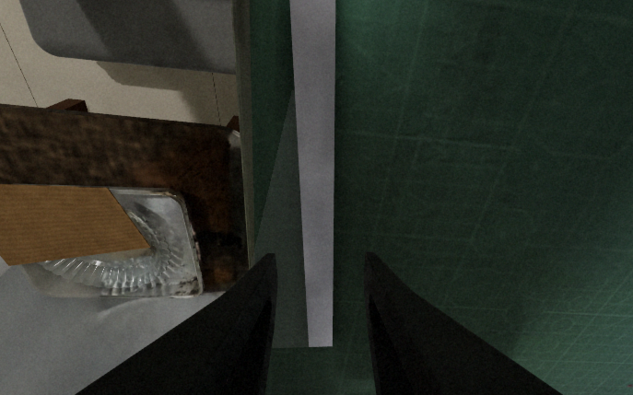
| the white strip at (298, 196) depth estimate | 146 mm |
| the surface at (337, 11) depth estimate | 112 mm |
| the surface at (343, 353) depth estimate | 210 mm |
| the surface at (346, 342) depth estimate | 205 mm |
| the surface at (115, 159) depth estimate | 706 mm |
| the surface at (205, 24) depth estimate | 637 mm |
